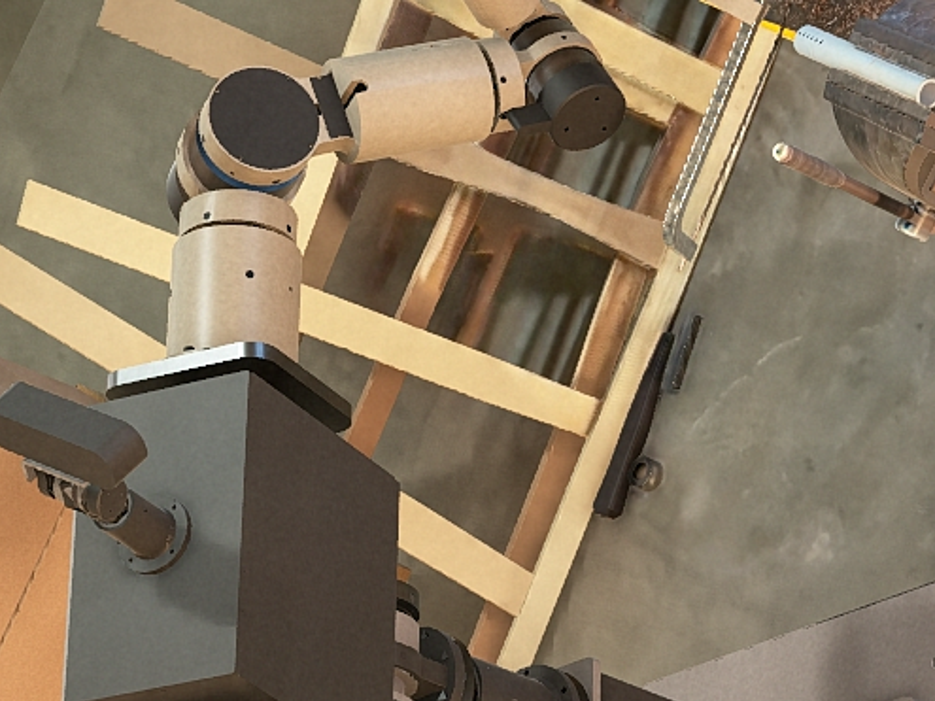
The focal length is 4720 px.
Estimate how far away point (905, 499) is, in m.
5.258
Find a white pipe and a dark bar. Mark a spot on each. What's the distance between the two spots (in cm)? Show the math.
White pipe: pixel (816, 42), depth ≈ 412.3 cm
Dark bar: pixel (629, 435), depth ≈ 559.3 cm
Offset in the image plane ≈ 35.7 cm
Depth offset = 559.3 - 412.3 = 147.0 cm
Total distance = sqrt(offset in the image plane^2 + depth offset^2) = sqrt(35.7^2 + 147.0^2) = 151.3 cm
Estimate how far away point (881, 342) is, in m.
5.367
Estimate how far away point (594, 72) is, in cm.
434.1
